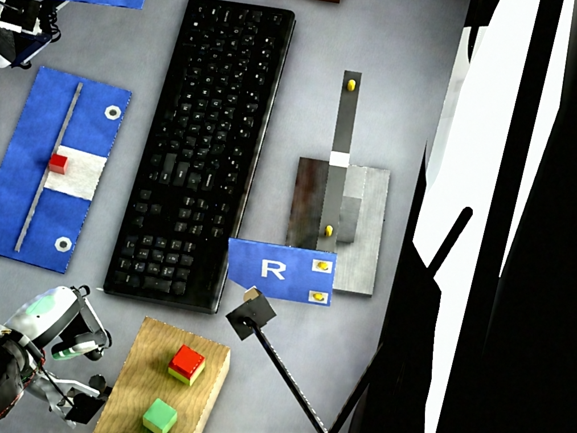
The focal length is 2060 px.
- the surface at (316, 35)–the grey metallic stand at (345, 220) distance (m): 0.32
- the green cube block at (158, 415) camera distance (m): 2.44
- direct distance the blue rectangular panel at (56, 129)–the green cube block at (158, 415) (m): 0.47
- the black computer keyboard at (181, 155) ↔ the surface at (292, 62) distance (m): 0.22
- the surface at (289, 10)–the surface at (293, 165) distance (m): 0.22
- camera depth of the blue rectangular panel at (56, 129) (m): 2.71
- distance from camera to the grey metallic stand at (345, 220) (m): 2.60
